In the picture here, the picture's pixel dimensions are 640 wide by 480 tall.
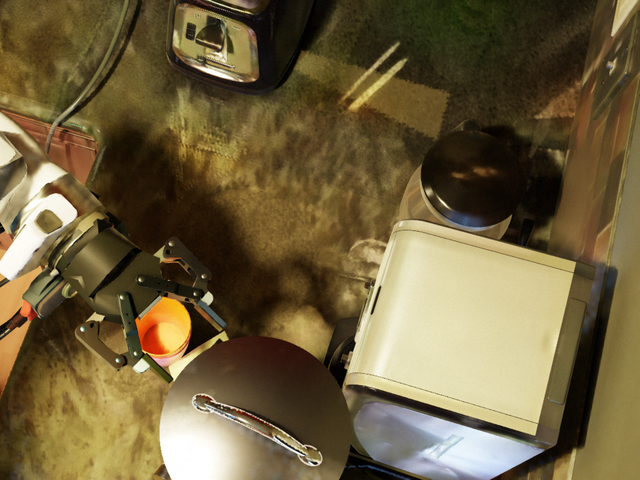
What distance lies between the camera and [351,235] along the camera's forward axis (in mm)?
1411

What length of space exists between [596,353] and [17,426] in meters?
0.72

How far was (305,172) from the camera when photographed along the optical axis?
4.718 ft

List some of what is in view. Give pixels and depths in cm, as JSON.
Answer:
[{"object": "kitchen appliance", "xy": [412, 376], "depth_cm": 98.2}]

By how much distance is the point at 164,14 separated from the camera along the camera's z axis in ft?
4.95

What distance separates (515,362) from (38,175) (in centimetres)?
50.3

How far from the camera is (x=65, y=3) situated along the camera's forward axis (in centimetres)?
149.9

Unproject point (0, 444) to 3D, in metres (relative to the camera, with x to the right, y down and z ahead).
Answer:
(-0.403, 0.258, 1.266)

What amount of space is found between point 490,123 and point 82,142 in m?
0.61

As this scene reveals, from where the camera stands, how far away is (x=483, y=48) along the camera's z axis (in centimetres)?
153.9

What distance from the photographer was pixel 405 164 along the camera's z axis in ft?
4.78

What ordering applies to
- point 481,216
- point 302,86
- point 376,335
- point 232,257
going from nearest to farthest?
point 376,335 < point 481,216 < point 232,257 < point 302,86

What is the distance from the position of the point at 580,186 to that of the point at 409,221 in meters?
0.38

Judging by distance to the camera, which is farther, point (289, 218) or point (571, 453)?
point (289, 218)

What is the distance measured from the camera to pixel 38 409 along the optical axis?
128.6cm

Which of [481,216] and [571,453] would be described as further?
[481,216]

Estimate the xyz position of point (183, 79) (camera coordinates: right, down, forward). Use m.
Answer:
(-0.199, -0.235, 1.472)

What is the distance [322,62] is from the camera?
1504 mm
